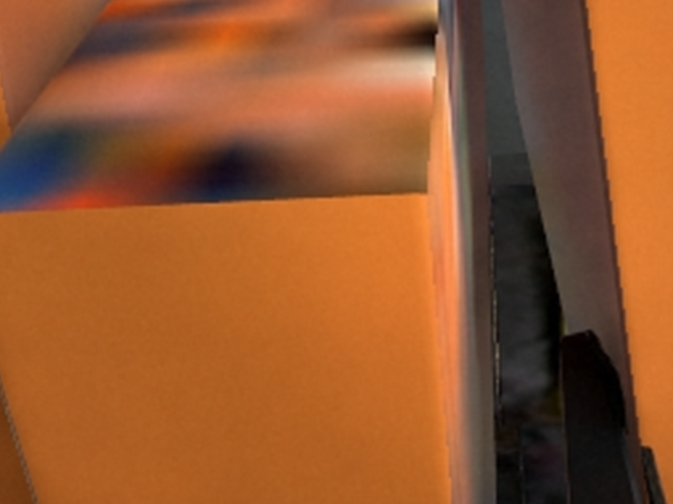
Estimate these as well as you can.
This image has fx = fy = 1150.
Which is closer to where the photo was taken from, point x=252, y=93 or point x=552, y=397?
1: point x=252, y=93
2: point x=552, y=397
1
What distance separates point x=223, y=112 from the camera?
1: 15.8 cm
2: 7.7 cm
2
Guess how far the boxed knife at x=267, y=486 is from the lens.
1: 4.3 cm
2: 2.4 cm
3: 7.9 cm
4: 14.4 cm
3
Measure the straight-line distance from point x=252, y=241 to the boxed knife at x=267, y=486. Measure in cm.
1.9 cm
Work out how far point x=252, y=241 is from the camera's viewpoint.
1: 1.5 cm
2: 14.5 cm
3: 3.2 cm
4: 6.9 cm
4
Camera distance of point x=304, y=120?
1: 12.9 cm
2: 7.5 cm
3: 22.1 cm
2
